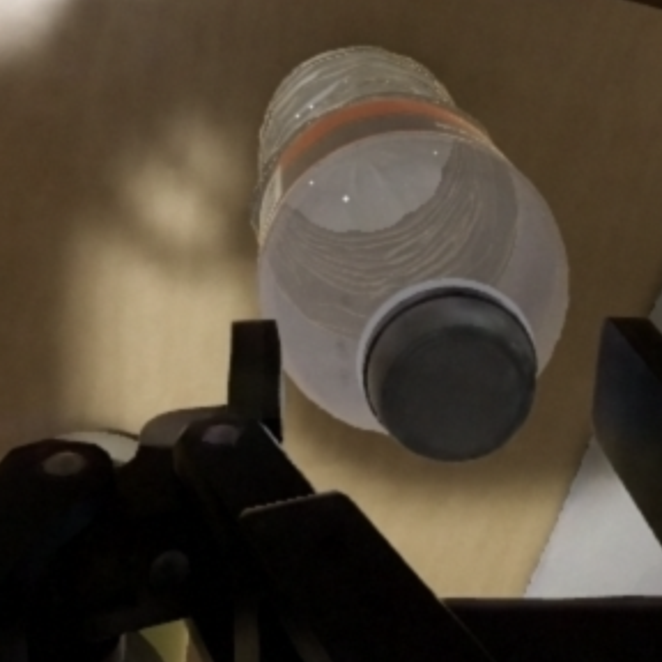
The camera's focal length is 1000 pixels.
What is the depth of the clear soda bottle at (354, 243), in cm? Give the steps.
Physical size ≈ 5.8 cm
Edges: (257, 279), (528, 179)
Apparent size = √((528 - 257)² + (279 - 179)²) = 289 px
Distance from the camera = focal length · physical size / apparent size = 1000 · 5.8 / 289 = 20.1 cm
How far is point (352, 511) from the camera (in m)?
0.096
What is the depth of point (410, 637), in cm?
8.0
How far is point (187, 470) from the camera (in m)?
0.114
